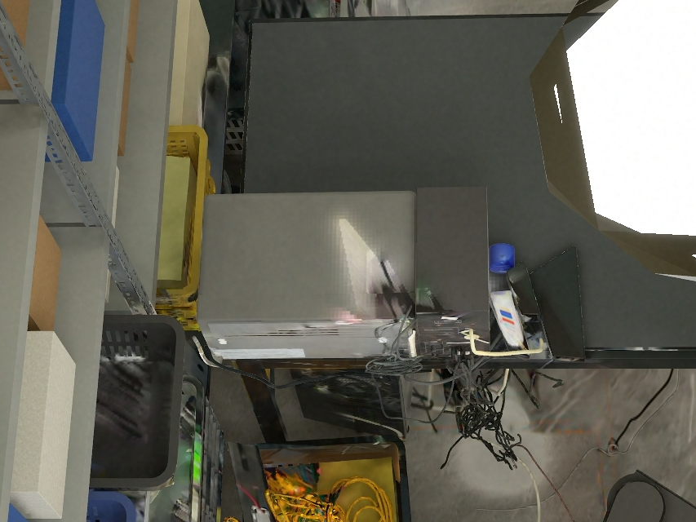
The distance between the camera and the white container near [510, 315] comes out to 3.08 m.
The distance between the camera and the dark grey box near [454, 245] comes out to 2.93 m.
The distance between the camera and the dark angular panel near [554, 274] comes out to 3.12 m.
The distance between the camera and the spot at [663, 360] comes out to 3.07 m.
